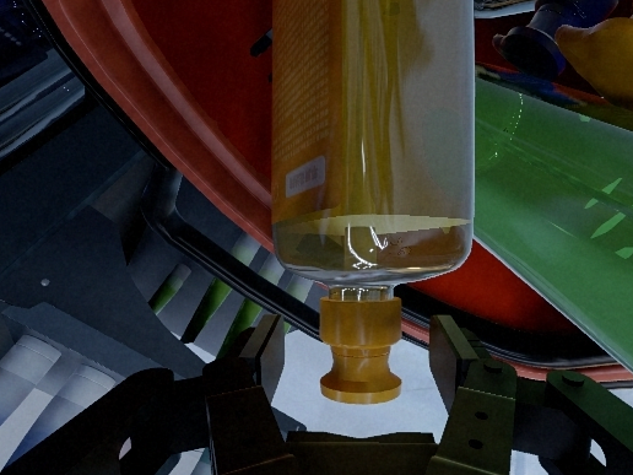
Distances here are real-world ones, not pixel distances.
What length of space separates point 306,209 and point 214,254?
146 millimetres

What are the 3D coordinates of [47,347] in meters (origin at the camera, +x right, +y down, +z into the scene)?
(-0.223, 0.092, 0.353)

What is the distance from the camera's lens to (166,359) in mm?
372

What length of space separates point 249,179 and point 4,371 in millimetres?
278

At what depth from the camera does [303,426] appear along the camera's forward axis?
41.2 cm

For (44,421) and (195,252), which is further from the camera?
(44,421)

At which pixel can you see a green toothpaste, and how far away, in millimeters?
(217,296), 511 millimeters

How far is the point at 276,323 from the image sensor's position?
14.2 cm

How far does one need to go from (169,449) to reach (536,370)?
7.87 inches

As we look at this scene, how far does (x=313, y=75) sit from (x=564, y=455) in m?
0.14

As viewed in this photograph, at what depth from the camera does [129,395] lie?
0.326 feet

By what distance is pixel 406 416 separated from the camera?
152.9 cm

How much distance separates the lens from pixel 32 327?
33.3 cm

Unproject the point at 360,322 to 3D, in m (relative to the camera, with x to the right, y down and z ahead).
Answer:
(0.017, 0.033, 0.157)

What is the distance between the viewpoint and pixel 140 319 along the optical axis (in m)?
0.37

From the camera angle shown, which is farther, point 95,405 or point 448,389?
point 448,389

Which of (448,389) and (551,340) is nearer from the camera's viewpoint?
(448,389)

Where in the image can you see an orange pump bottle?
(409, 55)

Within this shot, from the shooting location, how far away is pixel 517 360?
8.39 inches
